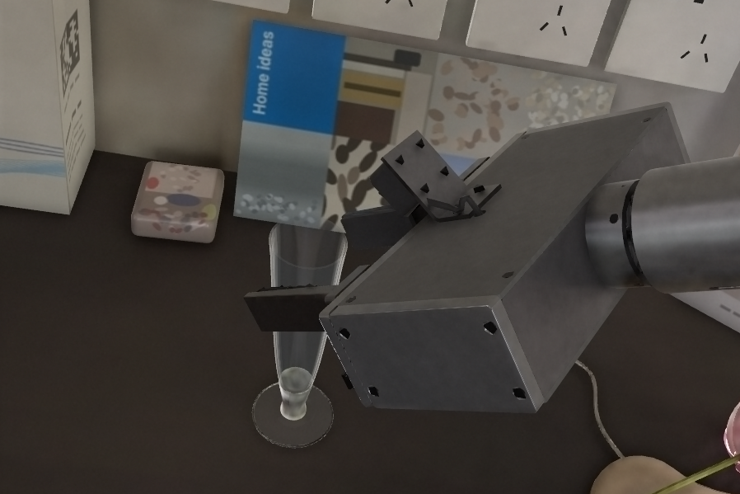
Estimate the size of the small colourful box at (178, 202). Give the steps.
Physical span: about 5.4 cm
Edge pixels: (136, 197), (219, 207)
Span in the image = sqrt((219 - 136)^2 + (207 - 197)^2) = 84 px
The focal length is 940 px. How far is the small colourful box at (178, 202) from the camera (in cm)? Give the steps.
Distance = focal length * physical span / span in the image = 940 * 5.4 / 84 = 60.4 cm
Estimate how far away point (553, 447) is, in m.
0.56
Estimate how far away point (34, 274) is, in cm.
59.0
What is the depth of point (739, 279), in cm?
32.1
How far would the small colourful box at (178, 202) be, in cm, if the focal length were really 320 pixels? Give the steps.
Distance = focal length * physical span / span in the image = 320 * 5.4 / 84 = 20.6 cm
